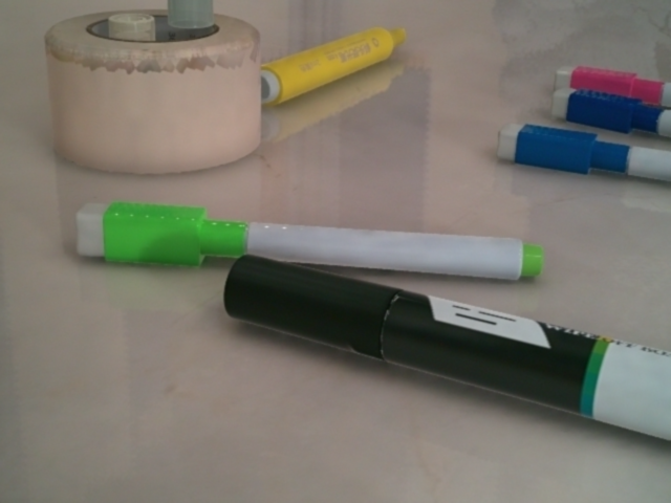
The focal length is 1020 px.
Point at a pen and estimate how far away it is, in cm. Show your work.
Location: (496, 358)
Edge pixels: (522, 399), (542, 322)
Size in pixels = √((542 − 522)² + (399 − 322)²) = 80 px
Real size ≈ 1.5 cm
Distance from the camera = focal length × real size ÷ size in pixels = 1020 × 1.5 ÷ 80 = 19.1 cm
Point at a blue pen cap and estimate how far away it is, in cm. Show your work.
Location: (537, 139)
Edge pixels: (498, 140), (626, 159)
Size in pixels = √((626 − 498)² + (159 − 140)²) = 129 px
Real size ≈ 4.1 cm
Distance from the camera = focal length × real size ÷ size in pixels = 1020 × 4.1 ÷ 129 = 32.4 cm
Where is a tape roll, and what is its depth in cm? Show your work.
Location: (146, 105)
Edge pixels: (48, 91), (261, 91)
Size in pixels = 261 − 48 = 213 px
Real size ≈ 6.7 cm
Distance from the camera = focal length × real size ÷ size in pixels = 1020 × 6.7 ÷ 213 = 32.1 cm
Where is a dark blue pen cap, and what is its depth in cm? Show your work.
Location: (586, 105)
Edge pixels: (551, 100), (657, 121)
Size in pixels = √((657 − 551)² + (121 − 100)²) = 108 px
Real size ≈ 4.0 cm
Distance from the camera = focal length × real size ÷ size in pixels = 1020 × 4.0 ÷ 108 = 37.8 cm
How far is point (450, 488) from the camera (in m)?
0.18
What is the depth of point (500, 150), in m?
0.34
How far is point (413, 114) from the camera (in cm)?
38.8
